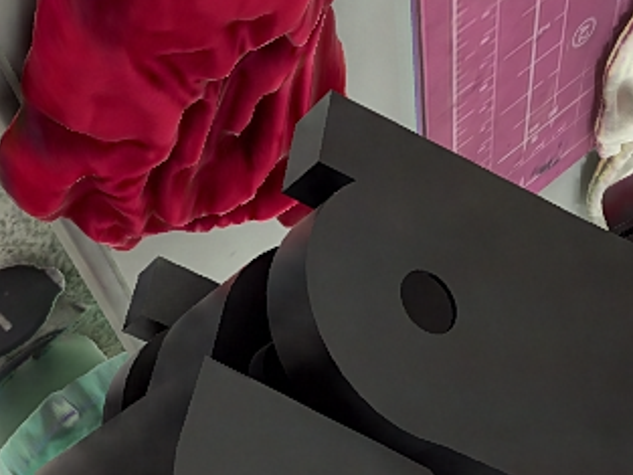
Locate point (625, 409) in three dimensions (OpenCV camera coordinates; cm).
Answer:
(1.4, 0.8, 4.7)

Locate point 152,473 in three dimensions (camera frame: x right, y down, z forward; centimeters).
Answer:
(-0.6, 0.9, 3.6)

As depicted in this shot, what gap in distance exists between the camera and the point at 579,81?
1.049 ft

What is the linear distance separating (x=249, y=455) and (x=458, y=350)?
0.011m

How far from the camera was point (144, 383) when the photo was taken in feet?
0.189

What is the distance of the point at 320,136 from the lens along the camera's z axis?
0.145 ft

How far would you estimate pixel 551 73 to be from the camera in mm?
302

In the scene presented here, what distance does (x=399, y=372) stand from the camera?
41 mm

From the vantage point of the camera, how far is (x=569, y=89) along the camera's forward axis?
318 mm

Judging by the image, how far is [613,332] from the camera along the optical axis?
0.049 m

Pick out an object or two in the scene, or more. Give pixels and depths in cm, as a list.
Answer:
- bunched red scrunchie [203, 57]: 15.8 cm

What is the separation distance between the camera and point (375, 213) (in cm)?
4.4
